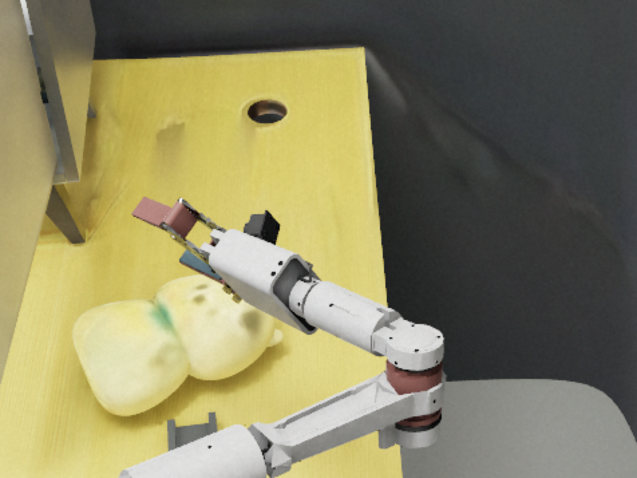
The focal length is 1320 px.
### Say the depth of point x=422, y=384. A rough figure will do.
1.1 m

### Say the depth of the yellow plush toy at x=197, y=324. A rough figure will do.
1.4 m

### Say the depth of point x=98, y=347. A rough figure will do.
1.4 m

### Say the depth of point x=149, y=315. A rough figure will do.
1.4 m

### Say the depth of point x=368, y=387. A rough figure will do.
1.1 m

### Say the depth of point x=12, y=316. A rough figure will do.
1.4 m

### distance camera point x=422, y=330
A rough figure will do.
1.1 m

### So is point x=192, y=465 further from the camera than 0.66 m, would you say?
Yes

